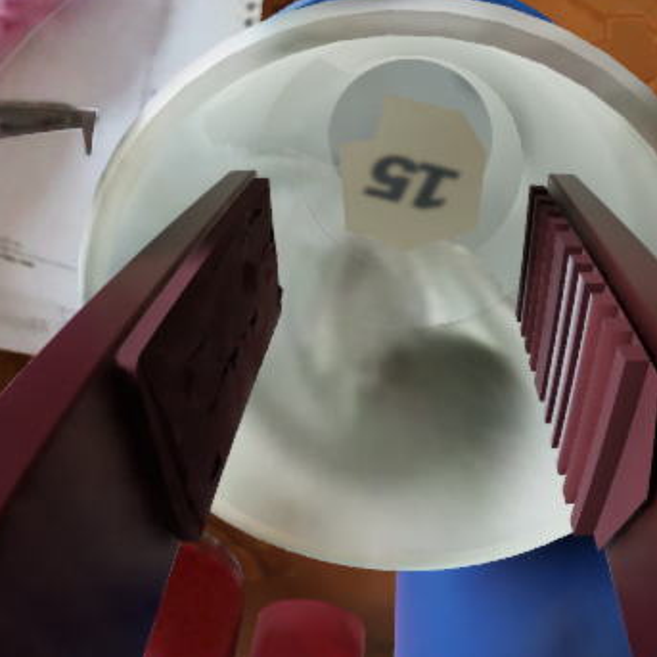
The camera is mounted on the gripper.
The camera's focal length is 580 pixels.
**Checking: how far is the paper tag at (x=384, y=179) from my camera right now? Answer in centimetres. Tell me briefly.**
Depth: 11.0 cm.

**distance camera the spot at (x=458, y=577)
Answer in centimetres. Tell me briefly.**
About 9.6 cm.

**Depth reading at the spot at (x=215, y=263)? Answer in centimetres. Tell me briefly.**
The camera is 5.5 cm from the spot at (x=215, y=263).

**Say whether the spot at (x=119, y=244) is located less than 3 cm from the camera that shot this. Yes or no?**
No.

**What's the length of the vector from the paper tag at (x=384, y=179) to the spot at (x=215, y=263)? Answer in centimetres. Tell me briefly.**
Around 6.3 cm.

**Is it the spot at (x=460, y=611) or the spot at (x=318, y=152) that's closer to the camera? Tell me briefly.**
The spot at (x=460, y=611) is nearer.

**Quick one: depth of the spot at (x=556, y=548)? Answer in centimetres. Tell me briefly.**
About 8.3 cm.

